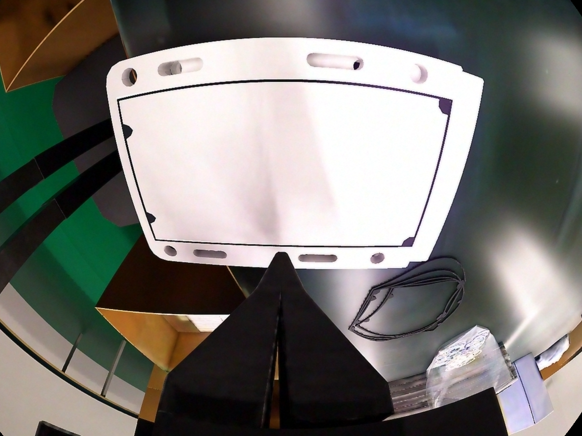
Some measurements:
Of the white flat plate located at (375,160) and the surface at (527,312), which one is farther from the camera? surface at (527,312)
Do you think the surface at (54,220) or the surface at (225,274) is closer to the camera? surface at (54,220)
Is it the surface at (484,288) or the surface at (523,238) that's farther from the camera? surface at (484,288)
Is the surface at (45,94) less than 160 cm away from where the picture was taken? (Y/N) Y
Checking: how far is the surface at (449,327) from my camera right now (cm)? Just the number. 26.5
